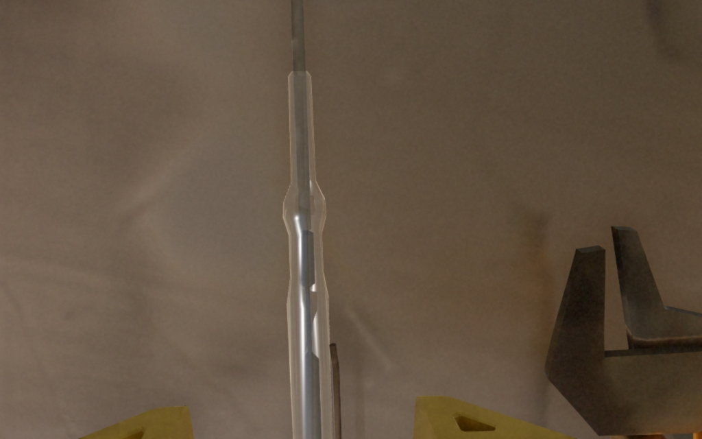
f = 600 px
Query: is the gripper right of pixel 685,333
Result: no
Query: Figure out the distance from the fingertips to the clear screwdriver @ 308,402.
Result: about 3.7 centimetres
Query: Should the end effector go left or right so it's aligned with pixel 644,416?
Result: right
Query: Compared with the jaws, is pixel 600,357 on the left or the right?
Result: right
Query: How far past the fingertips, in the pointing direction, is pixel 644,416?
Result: about 2.4 centimetres
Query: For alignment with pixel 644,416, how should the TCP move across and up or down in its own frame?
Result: 7.5 centimetres right and 3.0 centimetres down
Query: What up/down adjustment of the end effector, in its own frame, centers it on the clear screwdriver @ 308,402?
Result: 2.4 centimetres down
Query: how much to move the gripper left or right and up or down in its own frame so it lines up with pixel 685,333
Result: 8.5 centimetres right and 1.4 centimetres down
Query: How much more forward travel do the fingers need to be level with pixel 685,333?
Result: about 3.3 centimetres
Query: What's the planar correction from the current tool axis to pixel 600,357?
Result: 6.4 centimetres right and 1.6 centimetres down
